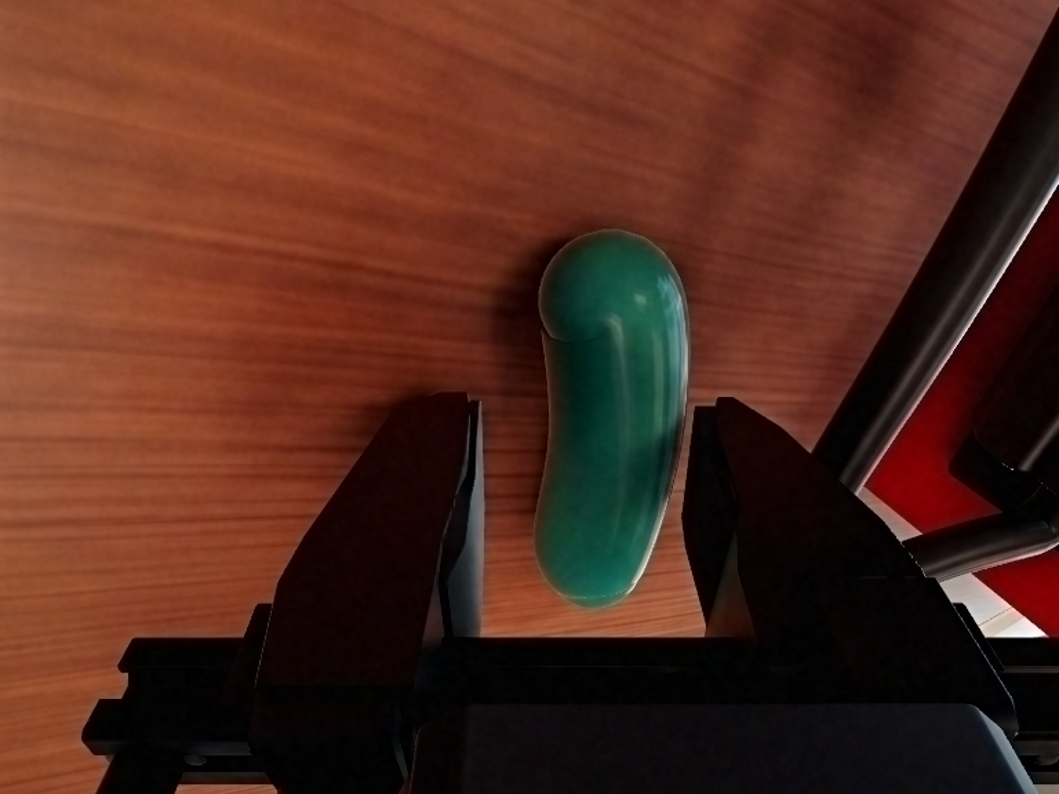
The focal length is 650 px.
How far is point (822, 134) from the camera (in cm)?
10.4
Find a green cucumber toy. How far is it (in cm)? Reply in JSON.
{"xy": [637, 353], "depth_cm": 8.5}
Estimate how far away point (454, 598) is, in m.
0.07
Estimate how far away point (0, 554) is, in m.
0.09
